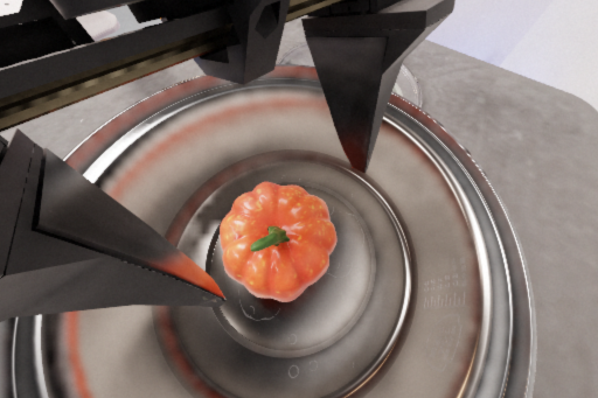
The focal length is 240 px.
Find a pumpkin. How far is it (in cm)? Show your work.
Pixel: (264, 253)
Opposite edges: (247, 289), (307, 192)
Apparent size = √((307 - 247)² + (289 - 192)²) = 114 px
True size ≈ 6.9 cm
Depth = focal length · true size / apparent size = 240 · 6.9 / 114 = 14.5 cm
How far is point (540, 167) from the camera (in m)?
0.342
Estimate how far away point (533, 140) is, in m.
0.370
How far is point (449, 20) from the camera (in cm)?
100.0
